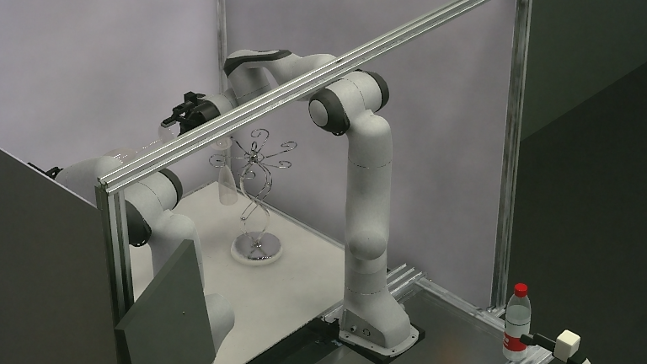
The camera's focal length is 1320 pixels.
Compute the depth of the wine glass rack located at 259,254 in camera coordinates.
3.82 m
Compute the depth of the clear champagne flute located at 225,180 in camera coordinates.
3.79 m
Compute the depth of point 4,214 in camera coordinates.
2.66 m
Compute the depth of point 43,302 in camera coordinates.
2.69 m
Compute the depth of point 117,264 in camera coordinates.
2.43 m
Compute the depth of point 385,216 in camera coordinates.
3.29 m
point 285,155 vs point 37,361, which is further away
point 285,155
